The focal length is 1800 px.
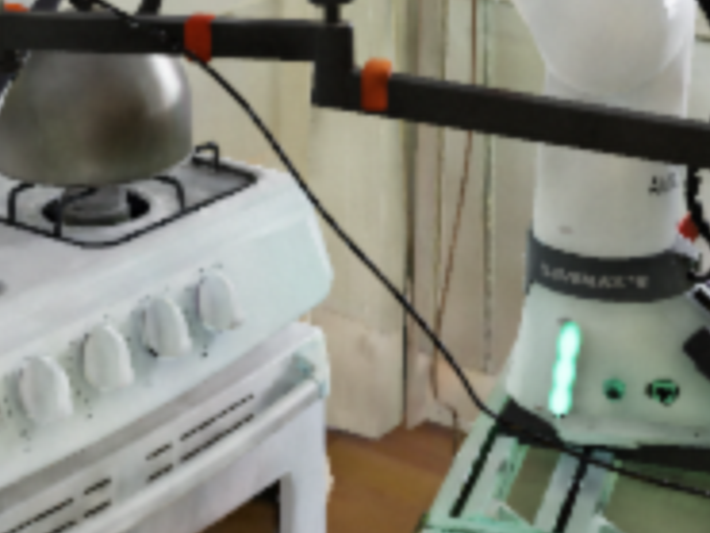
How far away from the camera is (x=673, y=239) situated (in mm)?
1417

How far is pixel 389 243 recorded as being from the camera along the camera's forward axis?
3026 millimetres

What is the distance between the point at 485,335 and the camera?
3.086 meters

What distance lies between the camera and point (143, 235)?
153.3 centimetres

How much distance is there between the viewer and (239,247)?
62.72 inches

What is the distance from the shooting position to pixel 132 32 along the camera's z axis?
108.9 cm
